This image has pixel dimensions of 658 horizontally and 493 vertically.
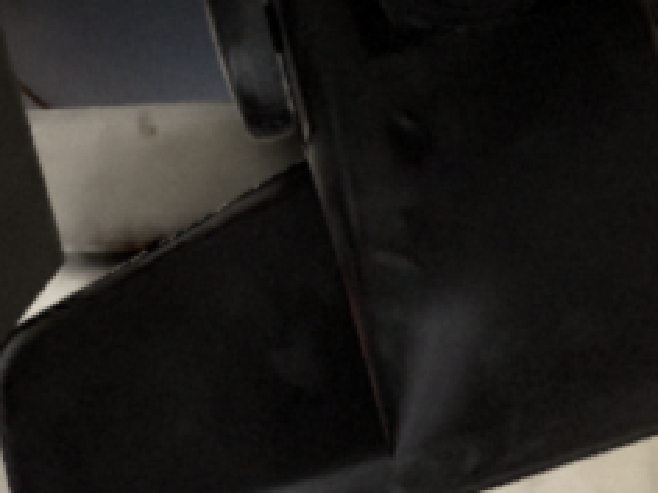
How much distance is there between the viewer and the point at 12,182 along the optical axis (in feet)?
0.309

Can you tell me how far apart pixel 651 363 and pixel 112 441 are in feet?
0.407

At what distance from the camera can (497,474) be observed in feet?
0.659

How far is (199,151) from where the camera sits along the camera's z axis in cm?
23.7

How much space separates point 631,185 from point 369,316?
2.55 inches

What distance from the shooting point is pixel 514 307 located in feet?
0.588

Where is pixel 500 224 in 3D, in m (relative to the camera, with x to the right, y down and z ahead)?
(0.037, -0.005, 0.176)

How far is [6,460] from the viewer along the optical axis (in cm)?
19.5

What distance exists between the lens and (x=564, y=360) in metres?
0.185

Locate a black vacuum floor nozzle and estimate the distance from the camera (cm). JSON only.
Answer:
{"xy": [394, 316], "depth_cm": 18.3}

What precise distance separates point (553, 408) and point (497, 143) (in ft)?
0.213

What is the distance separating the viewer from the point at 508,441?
0.196 meters

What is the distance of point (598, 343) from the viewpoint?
0.184 m

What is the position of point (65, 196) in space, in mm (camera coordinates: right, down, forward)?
(-68, -13, 236)
